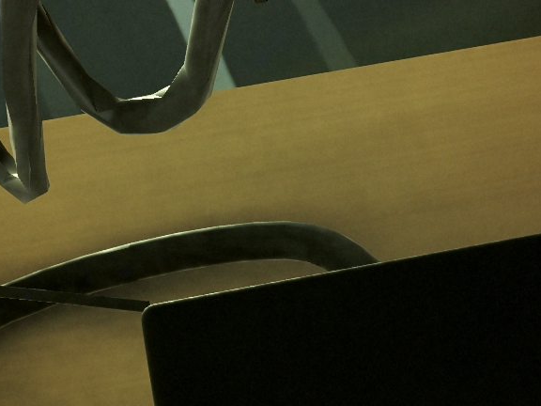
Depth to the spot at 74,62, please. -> It's roughly 0.19 m from the lens.
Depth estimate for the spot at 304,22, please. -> The spot at 304,22 sits about 1.39 m away.
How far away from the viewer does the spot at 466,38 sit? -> Looks like 1.32 m.
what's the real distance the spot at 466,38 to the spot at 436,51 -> Estimated: 0.03 m.
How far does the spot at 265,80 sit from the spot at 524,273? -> Close to 1.02 m.
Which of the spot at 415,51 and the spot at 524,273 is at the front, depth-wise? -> It's the spot at 524,273.
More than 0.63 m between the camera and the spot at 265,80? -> yes
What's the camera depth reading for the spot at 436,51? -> Close to 1.32 m.
